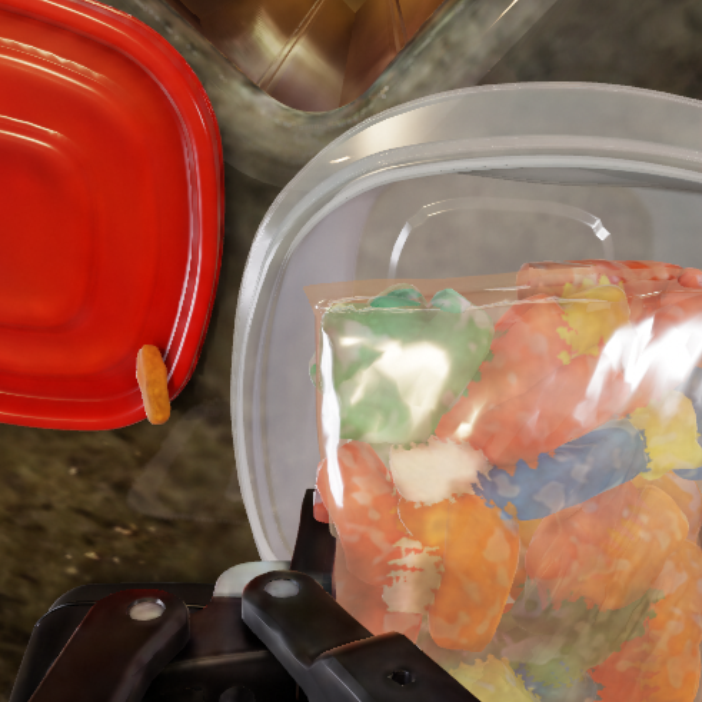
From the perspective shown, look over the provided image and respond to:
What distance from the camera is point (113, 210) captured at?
27.1 cm

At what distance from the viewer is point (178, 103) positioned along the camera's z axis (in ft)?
0.819

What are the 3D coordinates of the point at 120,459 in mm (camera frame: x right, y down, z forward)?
(-96, 45, 326)

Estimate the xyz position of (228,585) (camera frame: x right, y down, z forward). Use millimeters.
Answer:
(-19, 37, 123)

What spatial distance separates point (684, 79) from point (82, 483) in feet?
0.887

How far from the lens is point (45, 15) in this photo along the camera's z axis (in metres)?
0.239

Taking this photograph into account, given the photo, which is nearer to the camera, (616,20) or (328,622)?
(328,622)

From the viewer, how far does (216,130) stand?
26.0cm

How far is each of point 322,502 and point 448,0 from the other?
18.6 cm

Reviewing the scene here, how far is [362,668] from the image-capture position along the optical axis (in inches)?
3.45

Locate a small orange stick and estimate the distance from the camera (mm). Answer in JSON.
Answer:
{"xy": [150, 379], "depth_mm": 284}

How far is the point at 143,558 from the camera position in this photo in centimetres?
35.1

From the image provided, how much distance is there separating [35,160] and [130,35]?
0.173 ft

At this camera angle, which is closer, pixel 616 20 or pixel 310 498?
pixel 310 498

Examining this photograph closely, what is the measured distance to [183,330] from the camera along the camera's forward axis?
0.286m

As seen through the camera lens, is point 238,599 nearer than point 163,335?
Yes

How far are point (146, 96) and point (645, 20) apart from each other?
155 mm

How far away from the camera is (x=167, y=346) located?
29.7cm
